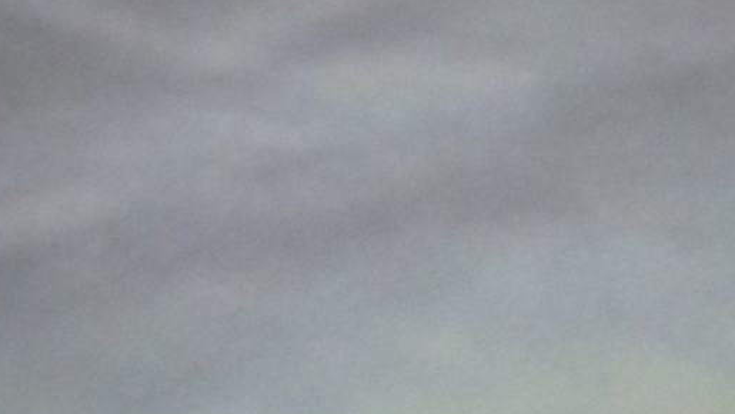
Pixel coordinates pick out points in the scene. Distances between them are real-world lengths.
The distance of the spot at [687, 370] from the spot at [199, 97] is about 5.2 cm.
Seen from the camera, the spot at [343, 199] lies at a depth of 38.9 cm.
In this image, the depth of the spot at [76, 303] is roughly 38.0 cm.
